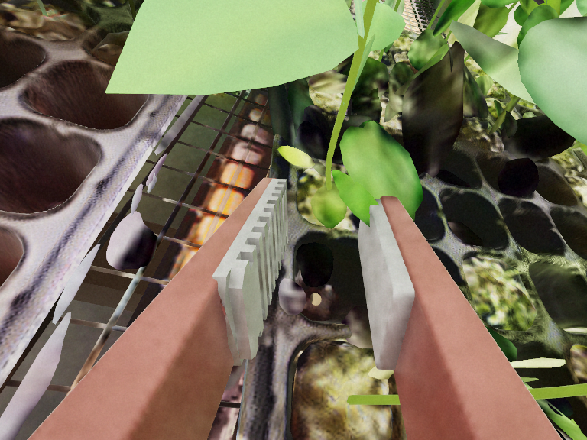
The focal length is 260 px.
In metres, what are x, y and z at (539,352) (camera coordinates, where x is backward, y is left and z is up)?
(-0.112, -0.116, -0.062)

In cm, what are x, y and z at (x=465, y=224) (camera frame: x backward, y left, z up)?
(-16.5, -11.8, -0.4)

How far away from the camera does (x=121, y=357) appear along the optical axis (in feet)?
0.092

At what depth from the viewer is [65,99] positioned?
0.443 feet

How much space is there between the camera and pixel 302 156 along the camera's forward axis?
13.3cm

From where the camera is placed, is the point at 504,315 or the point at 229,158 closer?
the point at 504,315

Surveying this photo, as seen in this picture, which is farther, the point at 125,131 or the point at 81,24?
the point at 81,24

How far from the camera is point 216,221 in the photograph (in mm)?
156

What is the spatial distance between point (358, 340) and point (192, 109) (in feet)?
0.470

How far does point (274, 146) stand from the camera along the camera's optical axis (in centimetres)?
14.1

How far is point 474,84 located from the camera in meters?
0.141

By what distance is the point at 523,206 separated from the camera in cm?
16.1

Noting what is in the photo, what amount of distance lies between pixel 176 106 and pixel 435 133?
13.8 cm

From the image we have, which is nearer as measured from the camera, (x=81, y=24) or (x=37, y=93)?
(x=37, y=93)

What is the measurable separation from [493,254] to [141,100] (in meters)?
0.203

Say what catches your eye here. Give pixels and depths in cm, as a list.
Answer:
- small seedling (235, 48): 2.8 cm
- long greenhouse bench (210, 231): 15.1 cm

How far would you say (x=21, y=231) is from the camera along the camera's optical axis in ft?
0.300

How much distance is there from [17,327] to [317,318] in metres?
0.106
